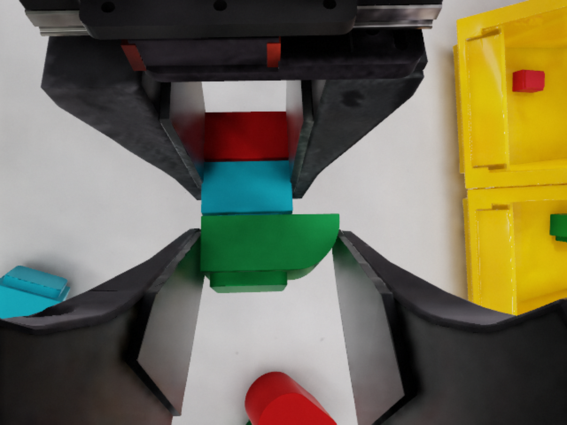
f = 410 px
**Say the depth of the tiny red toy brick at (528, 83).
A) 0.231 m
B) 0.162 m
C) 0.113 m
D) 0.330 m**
D

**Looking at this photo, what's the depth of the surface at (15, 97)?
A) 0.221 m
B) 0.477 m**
A

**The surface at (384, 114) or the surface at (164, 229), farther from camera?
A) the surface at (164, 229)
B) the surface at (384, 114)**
A

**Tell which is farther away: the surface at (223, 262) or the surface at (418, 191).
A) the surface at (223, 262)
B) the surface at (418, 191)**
B

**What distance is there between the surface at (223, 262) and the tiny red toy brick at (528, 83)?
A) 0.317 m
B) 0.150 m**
A

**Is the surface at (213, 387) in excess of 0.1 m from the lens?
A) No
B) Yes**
B

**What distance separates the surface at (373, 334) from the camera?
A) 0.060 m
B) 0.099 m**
B

